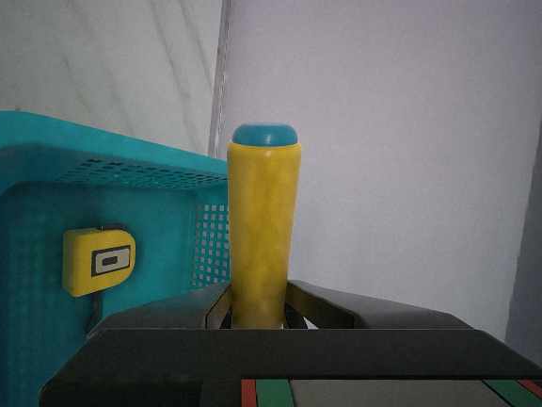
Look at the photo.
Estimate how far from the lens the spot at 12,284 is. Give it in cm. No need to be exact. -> 15
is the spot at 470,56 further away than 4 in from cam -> Yes
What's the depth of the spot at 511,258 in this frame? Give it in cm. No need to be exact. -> 23
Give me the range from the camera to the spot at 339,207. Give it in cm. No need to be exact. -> 30
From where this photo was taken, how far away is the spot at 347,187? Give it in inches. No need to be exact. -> 11
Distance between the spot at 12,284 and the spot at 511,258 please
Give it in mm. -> 426
